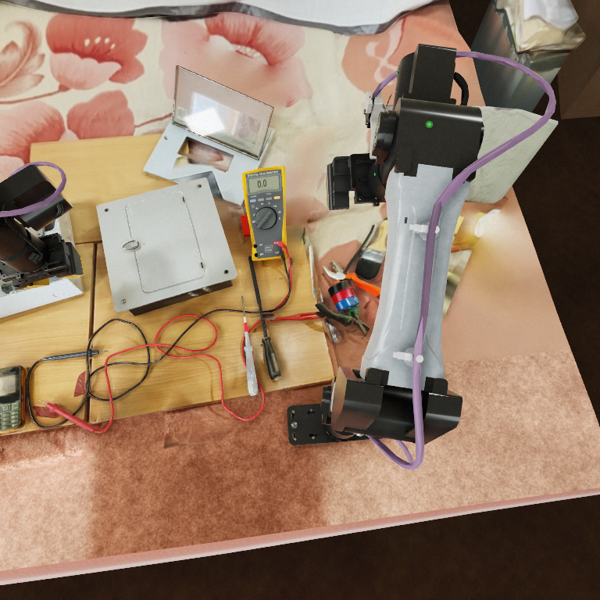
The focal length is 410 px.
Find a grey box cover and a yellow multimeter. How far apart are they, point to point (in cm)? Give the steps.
Grey box cover: pixel (194, 244), depth ≈ 84.7 cm
Yellow multimeter: pixel (268, 219), depth ≈ 85.6 cm
Gap in the image plane ≈ 16.2 cm
Depth gap = 85.6 - 84.7 = 0.9 cm
Straight-line distance = √(gap in the image plane² + depth gap²) = √(16.2² + 0.9²) = 16.2 cm
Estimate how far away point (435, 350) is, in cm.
32.2
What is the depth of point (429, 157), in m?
0.327
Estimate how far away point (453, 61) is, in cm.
38.1
